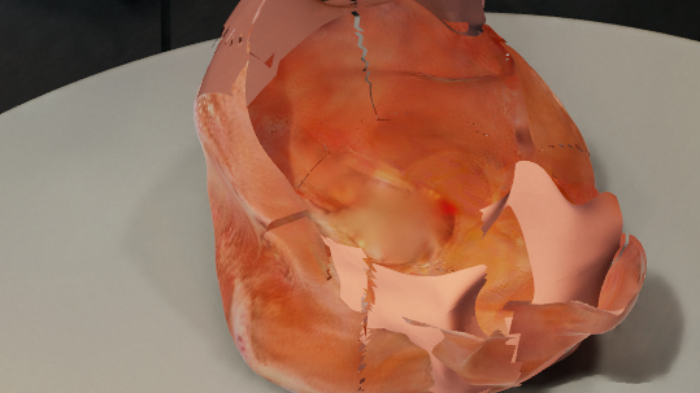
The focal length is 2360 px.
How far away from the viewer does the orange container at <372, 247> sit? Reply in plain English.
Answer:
Estimated at 1.27 meters.
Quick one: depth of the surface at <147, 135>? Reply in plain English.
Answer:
About 1.33 meters.
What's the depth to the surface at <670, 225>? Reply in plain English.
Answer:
That's 1.26 meters.
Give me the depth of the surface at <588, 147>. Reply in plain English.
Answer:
Roughly 1.30 meters from the viewpoint.
